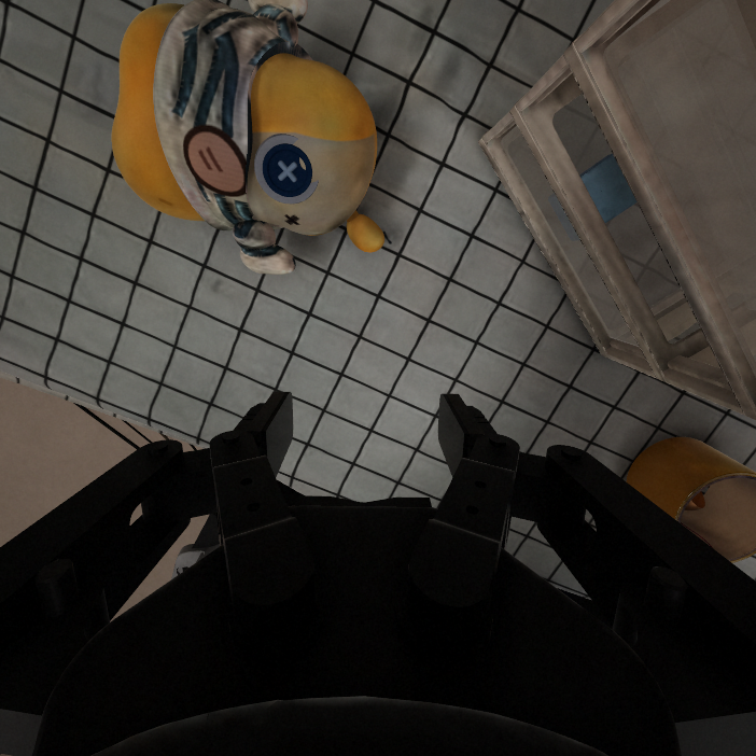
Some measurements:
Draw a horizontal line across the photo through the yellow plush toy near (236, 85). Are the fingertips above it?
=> No
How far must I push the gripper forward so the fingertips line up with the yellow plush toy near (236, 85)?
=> 6.6 centimeters
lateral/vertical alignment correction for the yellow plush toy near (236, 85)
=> Left 6.6 centimeters; up 14.9 centimeters
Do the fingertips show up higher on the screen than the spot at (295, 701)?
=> Yes
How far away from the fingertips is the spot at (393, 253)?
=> 18.1 centimeters
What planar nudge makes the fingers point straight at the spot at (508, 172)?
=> Right 11.0 centimeters; up 12.7 centimeters
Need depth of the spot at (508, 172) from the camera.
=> 27.9 centimeters
